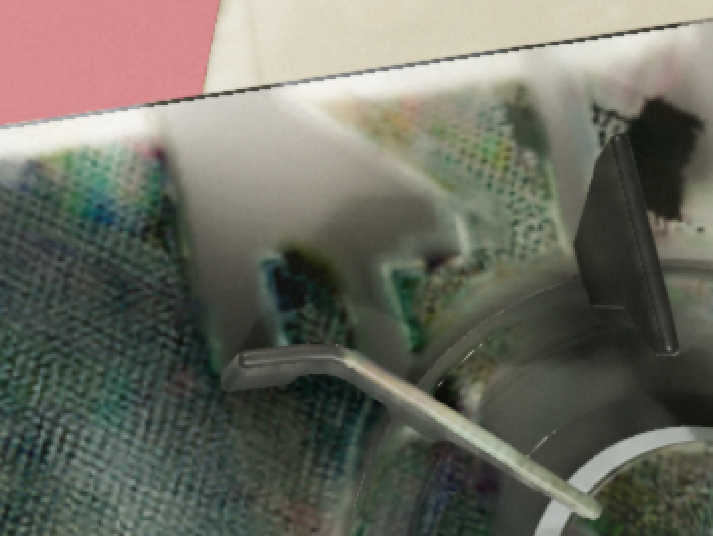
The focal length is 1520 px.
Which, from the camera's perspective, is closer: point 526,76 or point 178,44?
point 526,76

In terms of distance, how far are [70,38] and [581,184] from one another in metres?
1.016

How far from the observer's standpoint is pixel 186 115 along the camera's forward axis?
36.2 centimetres

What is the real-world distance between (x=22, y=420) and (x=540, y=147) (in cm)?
13.8

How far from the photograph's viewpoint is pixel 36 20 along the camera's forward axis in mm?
1319

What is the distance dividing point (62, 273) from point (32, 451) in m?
0.042

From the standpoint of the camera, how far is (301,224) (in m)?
0.359

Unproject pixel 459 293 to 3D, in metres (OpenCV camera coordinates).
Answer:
(0.024, 0.006, 0.359)

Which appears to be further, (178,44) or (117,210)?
(178,44)

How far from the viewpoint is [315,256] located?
35.8cm

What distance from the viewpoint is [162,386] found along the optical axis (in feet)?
1.155

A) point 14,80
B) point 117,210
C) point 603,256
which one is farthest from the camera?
point 14,80

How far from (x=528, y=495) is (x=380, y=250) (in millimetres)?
66

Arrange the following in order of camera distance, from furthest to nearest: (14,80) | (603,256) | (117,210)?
(14,80)
(117,210)
(603,256)

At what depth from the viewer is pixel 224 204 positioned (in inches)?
14.14

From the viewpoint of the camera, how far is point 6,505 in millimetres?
346

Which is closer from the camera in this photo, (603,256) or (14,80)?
(603,256)

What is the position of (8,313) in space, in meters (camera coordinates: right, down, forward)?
(-0.081, 0.011, 0.353)

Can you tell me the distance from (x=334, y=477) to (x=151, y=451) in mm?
43

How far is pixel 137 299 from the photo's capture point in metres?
0.355

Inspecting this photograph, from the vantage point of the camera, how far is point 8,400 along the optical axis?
0.350 metres

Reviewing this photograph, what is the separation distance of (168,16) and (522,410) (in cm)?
102.5

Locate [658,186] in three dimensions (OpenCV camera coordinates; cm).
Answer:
(7.2, -1.9, 36.5)
